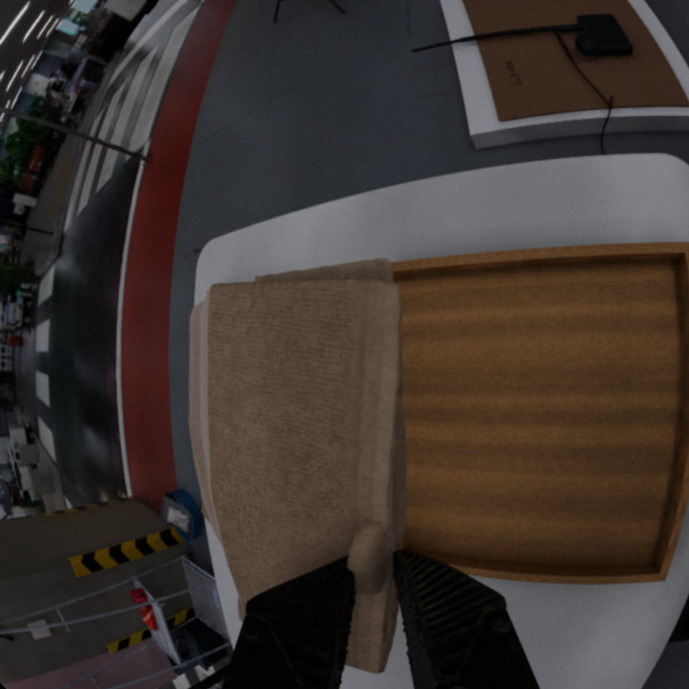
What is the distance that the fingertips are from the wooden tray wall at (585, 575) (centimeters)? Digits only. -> 20.9
